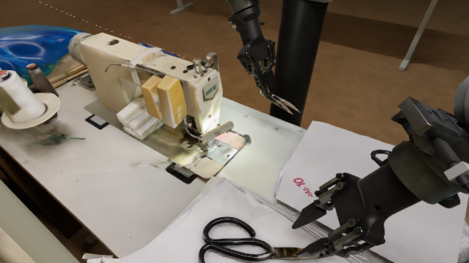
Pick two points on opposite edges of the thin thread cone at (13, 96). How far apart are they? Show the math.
Real span ≈ 7.0 cm
Endpoints: (1, 107), (26, 86)
Span in pixels = sqrt((26 - 1)^2 + (107 - 86)^2) = 33 px
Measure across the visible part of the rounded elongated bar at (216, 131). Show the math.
Real span ≈ 8.8 cm
Endpoints: (198, 141), (233, 123)
Span in pixels = sqrt((233 - 198)^2 + (141 - 123)^2) = 39 px
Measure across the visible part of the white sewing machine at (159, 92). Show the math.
Real span ≈ 51.8 cm
Endpoints: (78, 41), (244, 145)
Span in pixels = sqrt((244 - 78)^2 + (145 - 41)^2) = 196 px
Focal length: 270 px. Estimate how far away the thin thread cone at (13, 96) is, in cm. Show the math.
Depth = focal length * real span / span in pixels = 270 * 7.0 / 33 = 57.3 cm
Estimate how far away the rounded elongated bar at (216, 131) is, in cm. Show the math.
Depth = focal length * real span / span in pixels = 270 * 8.8 / 39 = 60.9 cm
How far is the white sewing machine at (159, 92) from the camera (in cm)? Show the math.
Depth = focal length * real span / span in pixels = 270 * 51.8 / 196 = 71.4 cm
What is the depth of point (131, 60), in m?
0.633
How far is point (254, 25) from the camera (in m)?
0.594
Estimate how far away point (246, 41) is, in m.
0.609
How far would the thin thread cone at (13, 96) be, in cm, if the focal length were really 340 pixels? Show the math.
Depth = focal length * real span / span in pixels = 340 * 7.0 / 33 = 72.1 cm
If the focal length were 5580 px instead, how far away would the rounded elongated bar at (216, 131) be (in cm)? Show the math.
Depth = focal length * real span / span in pixels = 5580 * 8.8 / 39 = 1259.1 cm
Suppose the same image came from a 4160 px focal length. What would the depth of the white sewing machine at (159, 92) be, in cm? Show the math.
Depth = focal length * real span / span in pixels = 4160 * 51.8 / 196 = 1099.4 cm
